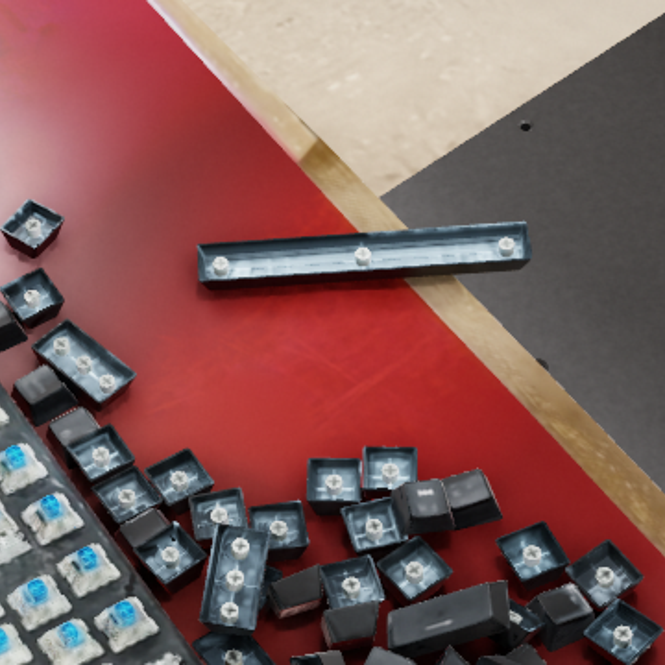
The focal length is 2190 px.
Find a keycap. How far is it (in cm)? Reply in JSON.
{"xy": [616, 641], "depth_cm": 68.2}
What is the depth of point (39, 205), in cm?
81.6
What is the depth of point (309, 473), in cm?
72.8
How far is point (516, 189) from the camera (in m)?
1.33
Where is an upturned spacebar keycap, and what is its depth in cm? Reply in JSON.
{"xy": [375, 263], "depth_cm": 78.9}
